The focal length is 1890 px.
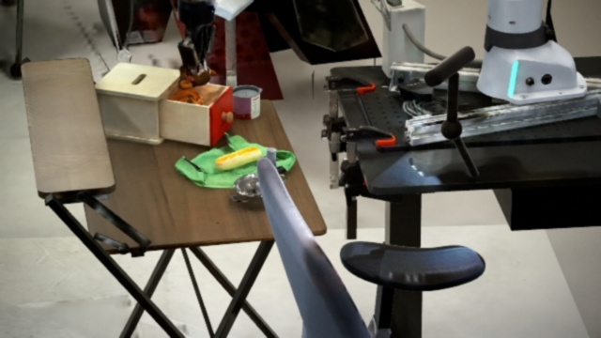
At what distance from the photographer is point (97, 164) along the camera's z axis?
140.35 inches

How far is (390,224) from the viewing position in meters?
3.961

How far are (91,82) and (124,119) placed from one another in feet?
0.346

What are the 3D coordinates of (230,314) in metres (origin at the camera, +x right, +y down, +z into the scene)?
(-0.137, 0.286, 3.707)

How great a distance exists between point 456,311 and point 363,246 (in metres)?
1.532

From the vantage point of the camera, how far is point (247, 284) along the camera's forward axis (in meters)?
3.685

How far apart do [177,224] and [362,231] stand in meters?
1.571

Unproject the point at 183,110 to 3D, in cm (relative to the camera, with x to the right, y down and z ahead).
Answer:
(-24.2, -12.1, 390.8)

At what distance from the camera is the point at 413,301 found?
404.2 cm

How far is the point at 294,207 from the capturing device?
2.854 m

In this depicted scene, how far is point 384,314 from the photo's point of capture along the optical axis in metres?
3.287

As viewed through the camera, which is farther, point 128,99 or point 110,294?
point 110,294

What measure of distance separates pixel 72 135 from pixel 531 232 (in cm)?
182.6

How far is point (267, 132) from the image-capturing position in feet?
13.125

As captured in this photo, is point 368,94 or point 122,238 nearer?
point 122,238

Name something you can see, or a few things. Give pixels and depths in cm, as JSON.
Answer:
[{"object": "wooden box", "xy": [138, 96], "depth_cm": 390.7}, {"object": "silver pot", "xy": [251, 201], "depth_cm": 367.5}, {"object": "bread roll", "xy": [226, 161], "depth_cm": 380.2}]

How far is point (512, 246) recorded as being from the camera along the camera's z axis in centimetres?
506.6

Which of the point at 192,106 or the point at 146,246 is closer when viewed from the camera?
the point at 146,246
